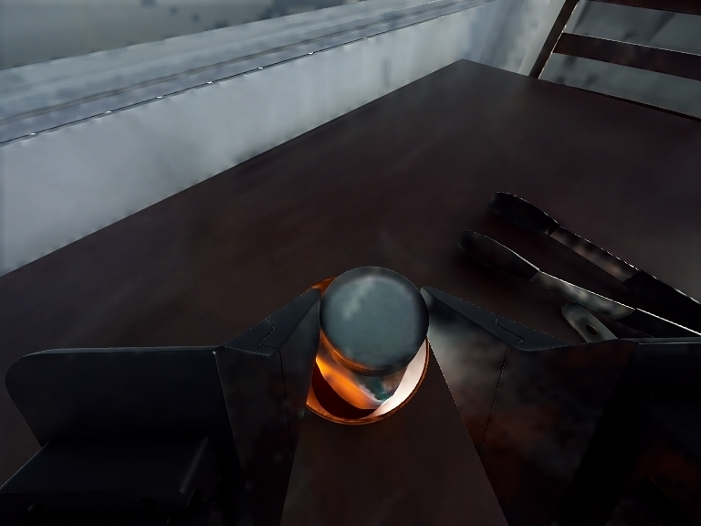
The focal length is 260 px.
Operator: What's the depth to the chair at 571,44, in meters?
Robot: ~0.648 meters
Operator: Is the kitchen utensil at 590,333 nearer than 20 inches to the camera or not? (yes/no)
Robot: yes
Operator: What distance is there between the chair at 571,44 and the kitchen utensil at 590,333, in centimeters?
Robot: ~81.5 centimeters
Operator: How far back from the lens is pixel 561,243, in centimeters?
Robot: ~29.0 centimeters
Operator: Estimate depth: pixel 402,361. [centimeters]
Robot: ~8.8 centimeters
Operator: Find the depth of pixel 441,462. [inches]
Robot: ~6.8 inches
